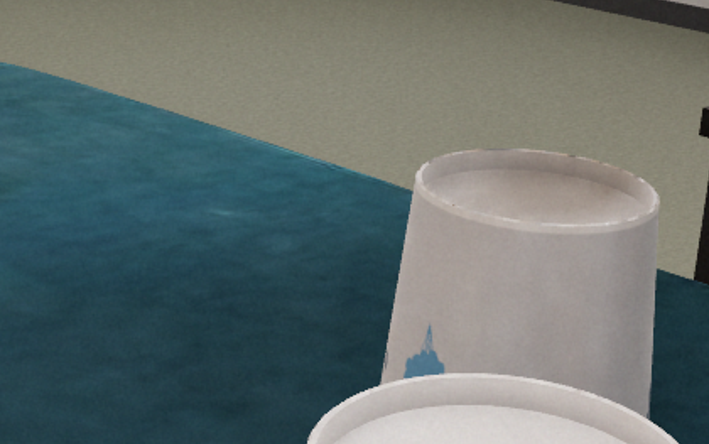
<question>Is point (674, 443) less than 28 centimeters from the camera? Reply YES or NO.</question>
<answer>YES</answer>
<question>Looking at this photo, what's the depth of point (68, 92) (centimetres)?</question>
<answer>about 68.2 centimeters</answer>
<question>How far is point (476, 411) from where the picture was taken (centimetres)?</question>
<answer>about 21.1 centimeters</answer>
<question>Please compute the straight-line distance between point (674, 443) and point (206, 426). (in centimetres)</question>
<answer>about 19.8 centimeters</answer>
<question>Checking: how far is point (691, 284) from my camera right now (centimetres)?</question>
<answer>about 49.0 centimeters</answer>
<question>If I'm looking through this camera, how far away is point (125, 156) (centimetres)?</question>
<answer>about 59.1 centimeters</answer>
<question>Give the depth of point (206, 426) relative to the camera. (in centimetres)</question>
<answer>about 37.2 centimeters</answer>
